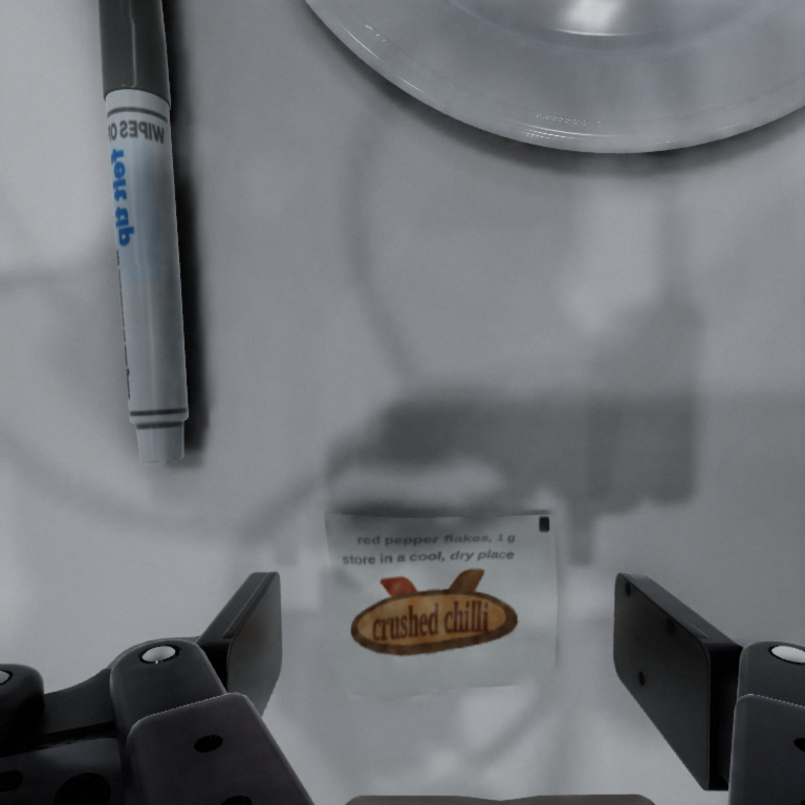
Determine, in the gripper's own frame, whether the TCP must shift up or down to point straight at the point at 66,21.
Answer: Up
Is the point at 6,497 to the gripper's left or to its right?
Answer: Left
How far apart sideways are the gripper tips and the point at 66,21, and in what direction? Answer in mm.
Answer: Left: 96mm
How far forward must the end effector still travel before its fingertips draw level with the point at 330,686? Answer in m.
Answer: Approx. 0.019m
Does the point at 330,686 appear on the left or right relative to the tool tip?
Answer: Left
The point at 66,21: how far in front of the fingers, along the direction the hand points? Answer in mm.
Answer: Approx. 20mm
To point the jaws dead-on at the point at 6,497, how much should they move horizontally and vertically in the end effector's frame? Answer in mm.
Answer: Left: 114mm, up: 20mm
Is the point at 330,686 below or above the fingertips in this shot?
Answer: Below
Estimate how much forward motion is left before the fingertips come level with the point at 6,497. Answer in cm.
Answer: Approx. 2.1cm
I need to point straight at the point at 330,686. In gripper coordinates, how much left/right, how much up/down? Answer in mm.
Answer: Left: 29mm, down: 30mm
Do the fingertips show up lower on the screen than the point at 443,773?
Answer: No
